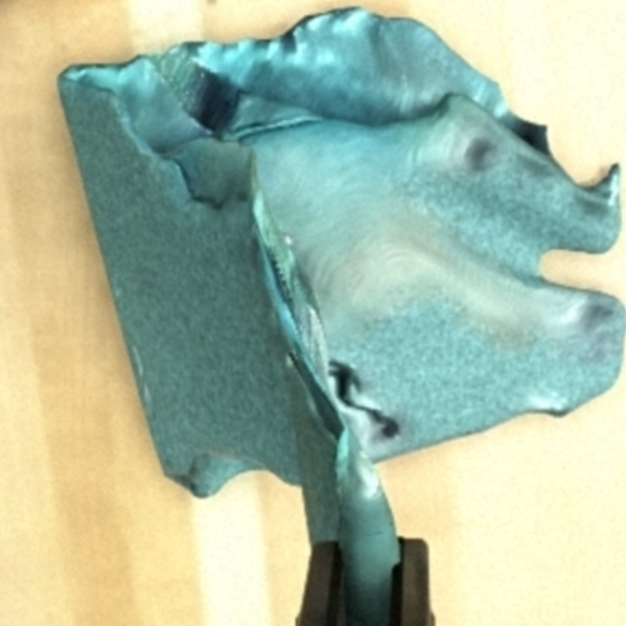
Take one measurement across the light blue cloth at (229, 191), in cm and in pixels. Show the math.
True size ≈ 21.1 cm
Edge pixels: (77, 63), (504, 422)
Apparent size = √((504 - 77)² + (422 - 63)²) = 558 px
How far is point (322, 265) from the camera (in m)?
0.32
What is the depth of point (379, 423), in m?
0.34
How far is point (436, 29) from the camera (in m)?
0.33
